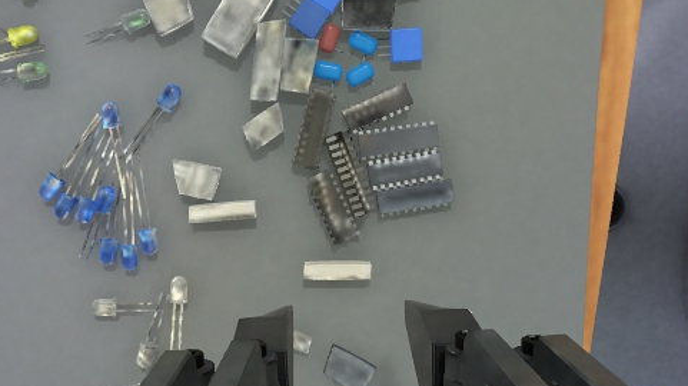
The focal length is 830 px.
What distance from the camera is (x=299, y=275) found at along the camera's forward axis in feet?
0.90

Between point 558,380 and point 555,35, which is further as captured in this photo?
point 555,35

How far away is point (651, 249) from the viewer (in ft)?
2.48

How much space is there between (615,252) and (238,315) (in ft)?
1.82

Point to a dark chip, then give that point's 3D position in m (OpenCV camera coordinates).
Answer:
(379, 110), at (0.011, -0.026, 0.268)

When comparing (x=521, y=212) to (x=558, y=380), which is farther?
(x=521, y=212)

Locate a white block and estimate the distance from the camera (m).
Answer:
[333,268], 0.268 m

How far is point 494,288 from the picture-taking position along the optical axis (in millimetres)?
278

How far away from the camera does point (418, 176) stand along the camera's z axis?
0.886ft

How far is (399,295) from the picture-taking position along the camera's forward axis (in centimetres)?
27.6

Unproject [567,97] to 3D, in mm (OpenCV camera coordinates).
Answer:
(72, -30, 273)

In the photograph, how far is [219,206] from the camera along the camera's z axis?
0.27 meters

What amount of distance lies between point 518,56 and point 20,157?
0.17 m

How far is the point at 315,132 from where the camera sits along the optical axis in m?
0.27

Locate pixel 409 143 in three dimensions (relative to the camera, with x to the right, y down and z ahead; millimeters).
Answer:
(21, -16, 267)

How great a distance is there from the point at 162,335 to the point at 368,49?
11.6 cm

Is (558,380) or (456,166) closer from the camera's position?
(558,380)

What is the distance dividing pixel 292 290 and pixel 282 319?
7.6 centimetres

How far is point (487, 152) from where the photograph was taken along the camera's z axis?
0.898 feet
